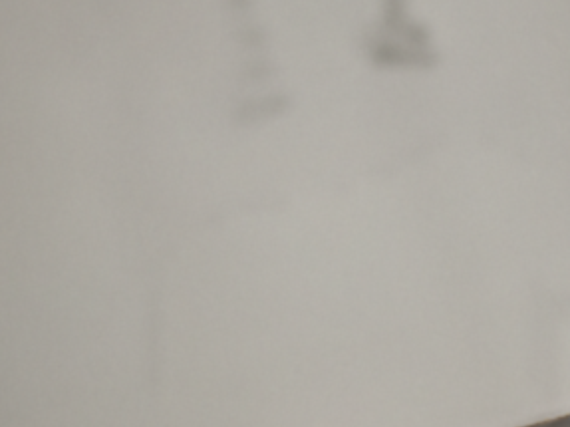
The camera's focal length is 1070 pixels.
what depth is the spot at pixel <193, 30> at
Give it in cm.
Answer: approx. 28.9 cm
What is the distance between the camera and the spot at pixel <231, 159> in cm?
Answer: approx. 27.3 cm
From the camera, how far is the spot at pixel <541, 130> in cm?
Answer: approx. 29.2 cm
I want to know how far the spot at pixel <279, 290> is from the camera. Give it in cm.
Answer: approx. 26.0 cm
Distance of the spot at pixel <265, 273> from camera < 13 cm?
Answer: no
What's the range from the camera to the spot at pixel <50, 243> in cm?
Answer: approx. 25.6 cm
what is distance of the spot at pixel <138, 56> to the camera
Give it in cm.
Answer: approx. 28.2 cm
